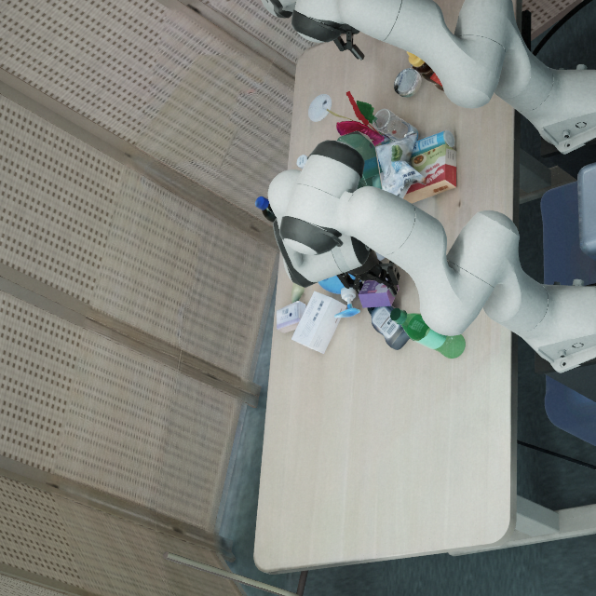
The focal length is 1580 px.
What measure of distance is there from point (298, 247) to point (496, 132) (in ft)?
2.77

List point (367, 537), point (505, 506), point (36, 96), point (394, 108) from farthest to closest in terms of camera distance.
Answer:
point (36, 96) → point (394, 108) → point (367, 537) → point (505, 506)

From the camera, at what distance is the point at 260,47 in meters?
4.24

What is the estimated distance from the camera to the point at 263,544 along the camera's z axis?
11.804 ft

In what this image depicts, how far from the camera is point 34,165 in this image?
13.658 feet

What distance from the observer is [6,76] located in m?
4.08

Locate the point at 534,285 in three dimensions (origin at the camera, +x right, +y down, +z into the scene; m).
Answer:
(0.461, -0.025, 3.083)

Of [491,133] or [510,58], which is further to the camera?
[491,133]

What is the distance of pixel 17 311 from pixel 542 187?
1.44 m

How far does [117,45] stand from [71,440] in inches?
41.44

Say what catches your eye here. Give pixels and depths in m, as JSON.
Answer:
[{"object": "colourful decoration", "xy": [345, 128], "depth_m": 3.667}, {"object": "white box", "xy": [310, 336], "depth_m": 3.642}]

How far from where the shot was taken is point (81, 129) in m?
4.27

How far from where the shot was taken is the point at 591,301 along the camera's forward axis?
123.18 inches

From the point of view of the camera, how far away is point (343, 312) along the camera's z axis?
3.62 metres

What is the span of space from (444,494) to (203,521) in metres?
1.40

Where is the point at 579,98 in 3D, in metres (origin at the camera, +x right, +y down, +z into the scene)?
(0.590, -0.418, 3.304)

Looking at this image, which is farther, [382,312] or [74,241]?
[74,241]

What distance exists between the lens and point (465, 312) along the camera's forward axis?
2.97m
